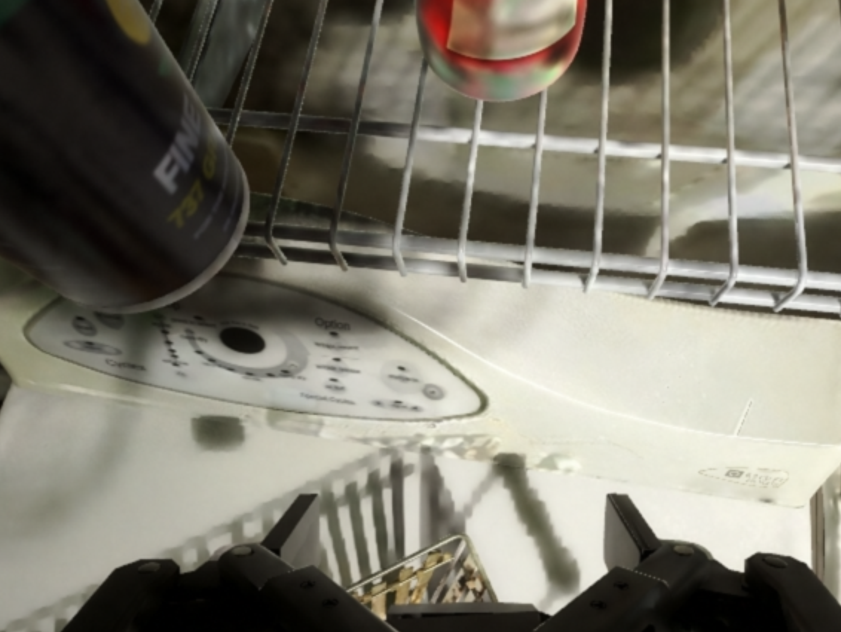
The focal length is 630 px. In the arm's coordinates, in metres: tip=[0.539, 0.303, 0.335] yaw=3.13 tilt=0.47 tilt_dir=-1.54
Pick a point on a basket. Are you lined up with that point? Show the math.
Basket: pixel (465, 573)
Going straight down, the gripper lands at: (472, 540)
Error right in the picture ≈ -0.004 m
Error up in the picture ≈ -0.023 m
Picture right, in the arm's axes = (cos(yaw), sin(yaw)) = (cos(3.13), sin(3.13)) = (-1.000, 0.012)
Picture up, in the arm's axes = (-sin(yaw), cos(yaw)) = (-0.012, -1.000)
Move = error right * picture right + error up * picture up = -0.004 * (-1.000, 0.012) + (-0.023) * (-0.012, -1.000) = (0.004, 0.023) m
New position = tip + move = (0.539, 0.303) + (0.004, 0.023) = (0.543, 0.326) m
Length of the move = sqrt(0.004^2 + 0.023^2) = 0.023 m
Lined up (within 0.02 m)? 0.023 >= 0.02, so no
